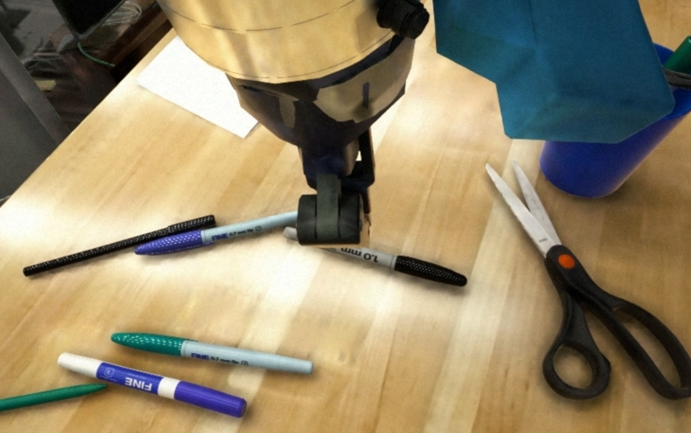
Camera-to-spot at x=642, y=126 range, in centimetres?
The spot at x=642, y=126 sits about 13.8 centimetres away.

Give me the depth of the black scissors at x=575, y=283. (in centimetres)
Roughly 33.8 centimetres from the viewpoint.

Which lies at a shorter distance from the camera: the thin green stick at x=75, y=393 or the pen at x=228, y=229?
The thin green stick is closer.

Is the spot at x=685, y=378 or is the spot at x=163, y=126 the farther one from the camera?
The spot at x=163, y=126, it's more distant.

